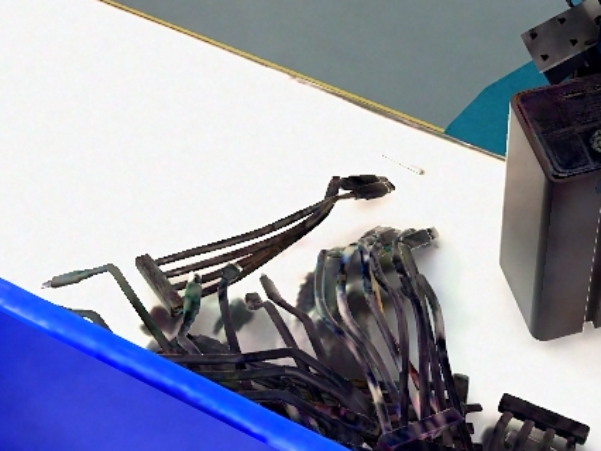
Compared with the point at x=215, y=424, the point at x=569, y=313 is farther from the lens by twenty-one centimetres.
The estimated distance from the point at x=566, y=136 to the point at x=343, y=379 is eighteen centimetres.
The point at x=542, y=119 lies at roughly eighty-seven centimetres from the camera.
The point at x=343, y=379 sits eighty-nine centimetres from the camera.
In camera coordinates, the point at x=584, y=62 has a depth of eighty-two centimetres.
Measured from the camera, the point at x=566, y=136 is eighty-six centimetres away.
